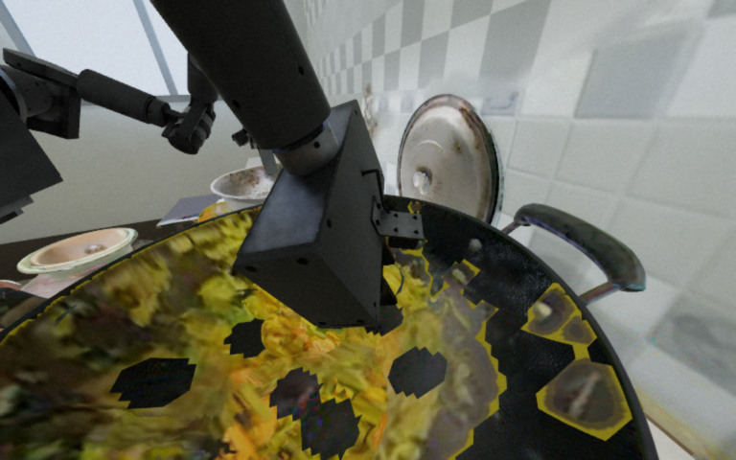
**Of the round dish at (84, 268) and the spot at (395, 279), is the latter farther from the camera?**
No

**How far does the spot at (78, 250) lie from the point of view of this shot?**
124.2 cm

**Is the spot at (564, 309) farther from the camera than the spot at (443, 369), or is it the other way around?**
The spot at (443, 369)

